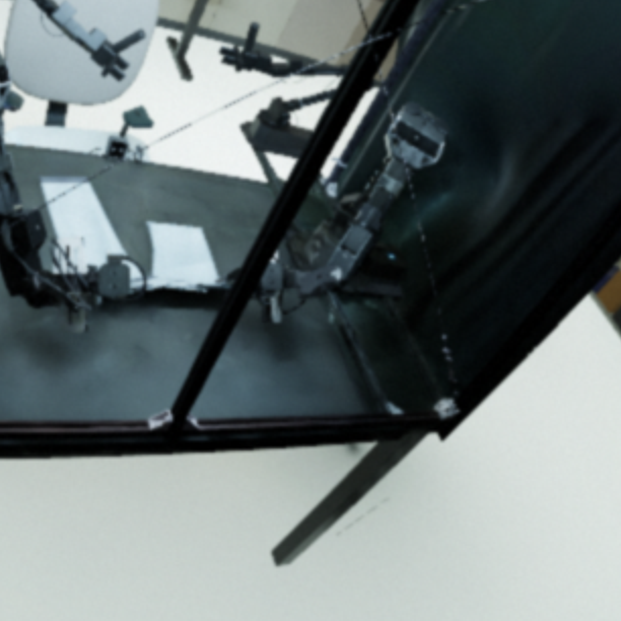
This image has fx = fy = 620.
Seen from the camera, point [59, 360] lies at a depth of 91 cm.
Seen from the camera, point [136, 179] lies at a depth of 134 cm.
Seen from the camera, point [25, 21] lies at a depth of 156 cm.
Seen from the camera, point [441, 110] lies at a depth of 135 cm.
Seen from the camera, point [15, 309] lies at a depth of 93 cm.
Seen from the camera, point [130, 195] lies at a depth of 129 cm.
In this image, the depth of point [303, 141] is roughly 172 cm.
